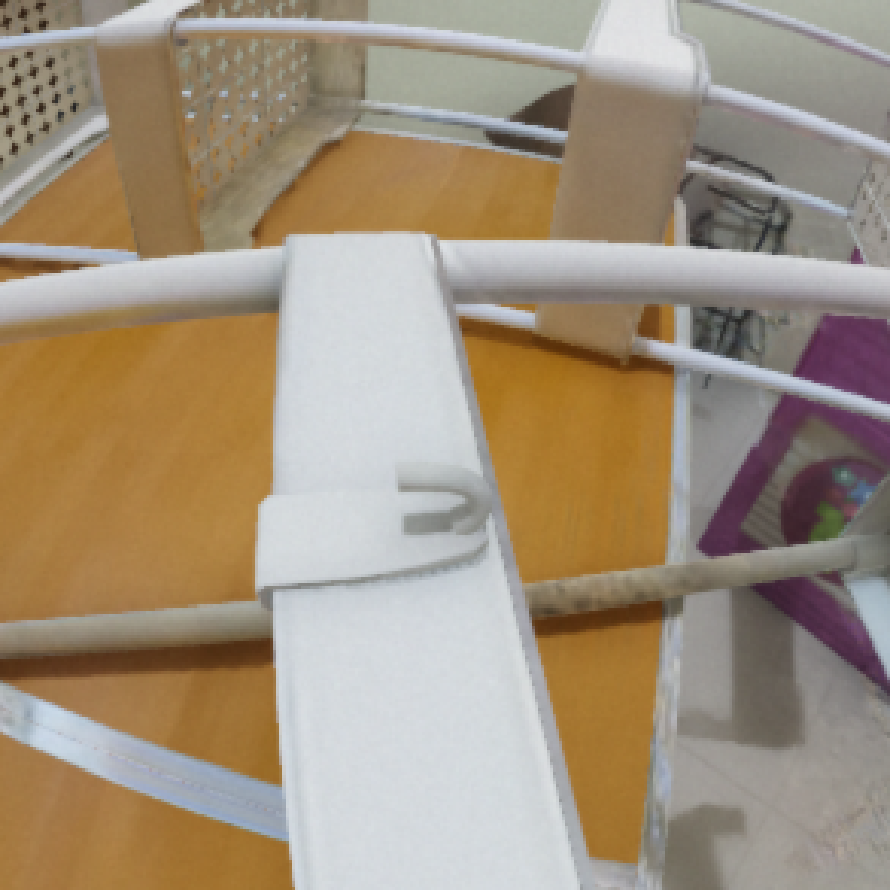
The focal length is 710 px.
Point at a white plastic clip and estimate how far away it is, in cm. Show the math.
Position in the image: (399, 536)
Edge pixels: (255, 556), (491, 497)
Apparent span = √((491 - 255)² + (556 - 497)²) = 243 px
True span ≈ 3.6 cm
Distance from the camera = focal length × true span / apparent span = 710 × 3.6 / 243 = 10.5 cm
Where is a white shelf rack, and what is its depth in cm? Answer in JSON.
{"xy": [630, 189], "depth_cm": 34.1}
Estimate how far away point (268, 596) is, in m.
0.10
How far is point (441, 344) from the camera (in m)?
0.14
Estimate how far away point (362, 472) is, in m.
0.12
